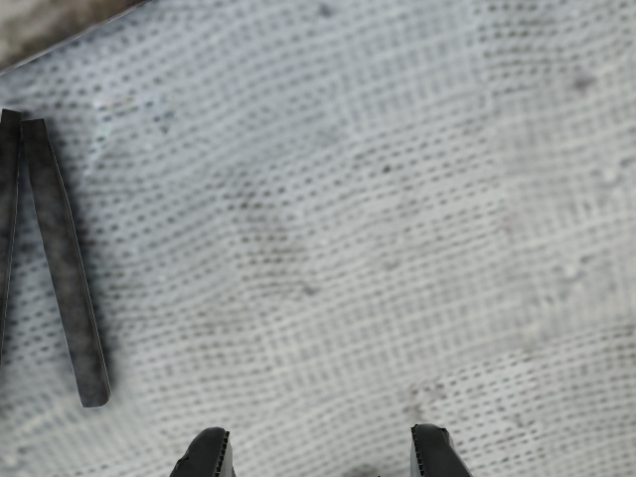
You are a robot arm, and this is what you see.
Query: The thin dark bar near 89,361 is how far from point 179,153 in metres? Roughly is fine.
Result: 0.07 metres
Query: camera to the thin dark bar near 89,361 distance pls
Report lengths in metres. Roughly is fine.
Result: 0.20 metres
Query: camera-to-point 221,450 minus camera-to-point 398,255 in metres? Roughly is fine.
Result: -0.12 metres
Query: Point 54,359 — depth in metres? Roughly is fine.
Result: 0.21 metres
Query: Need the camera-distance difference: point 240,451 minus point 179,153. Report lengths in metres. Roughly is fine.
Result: 0.03 metres
